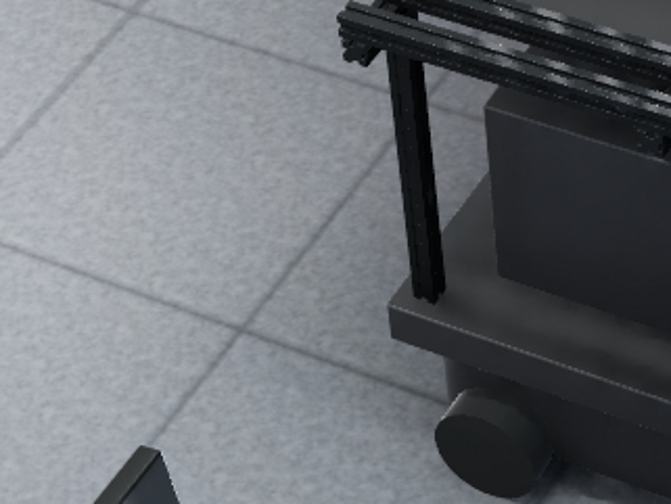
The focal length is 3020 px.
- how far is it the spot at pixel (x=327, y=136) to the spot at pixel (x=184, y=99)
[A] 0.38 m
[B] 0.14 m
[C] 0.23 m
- [C] 0.23 m
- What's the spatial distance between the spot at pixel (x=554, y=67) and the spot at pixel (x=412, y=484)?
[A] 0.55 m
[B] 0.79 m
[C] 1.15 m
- [B] 0.79 m
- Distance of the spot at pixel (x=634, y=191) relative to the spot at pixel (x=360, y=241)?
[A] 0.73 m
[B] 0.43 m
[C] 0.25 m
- [A] 0.73 m
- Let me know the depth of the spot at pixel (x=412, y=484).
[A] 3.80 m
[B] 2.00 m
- [A] 3.80 m
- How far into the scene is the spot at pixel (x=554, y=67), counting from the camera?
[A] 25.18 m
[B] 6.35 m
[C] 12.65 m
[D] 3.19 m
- [D] 3.19 m
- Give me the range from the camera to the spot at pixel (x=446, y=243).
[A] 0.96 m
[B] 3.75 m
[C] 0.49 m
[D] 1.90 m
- [B] 3.75 m
